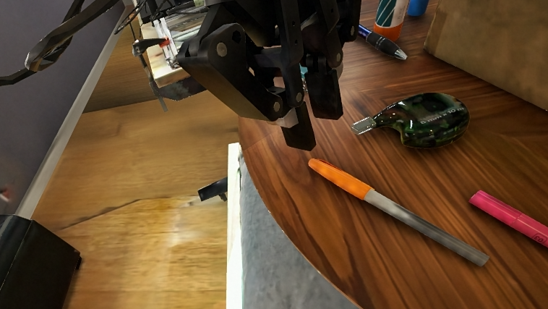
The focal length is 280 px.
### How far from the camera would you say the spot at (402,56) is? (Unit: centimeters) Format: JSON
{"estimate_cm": 32.2}

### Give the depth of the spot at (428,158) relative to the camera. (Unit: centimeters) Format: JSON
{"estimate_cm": 24.6}

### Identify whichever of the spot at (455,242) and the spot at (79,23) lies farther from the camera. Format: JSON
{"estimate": "spot at (455,242)"}

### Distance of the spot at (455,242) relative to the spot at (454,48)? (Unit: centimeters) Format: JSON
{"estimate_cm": 19.2}

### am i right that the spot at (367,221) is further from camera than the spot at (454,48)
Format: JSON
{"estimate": false}

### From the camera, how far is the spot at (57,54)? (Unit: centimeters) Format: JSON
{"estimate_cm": 16.4}

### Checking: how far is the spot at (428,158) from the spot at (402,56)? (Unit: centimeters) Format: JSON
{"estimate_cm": 12.5}

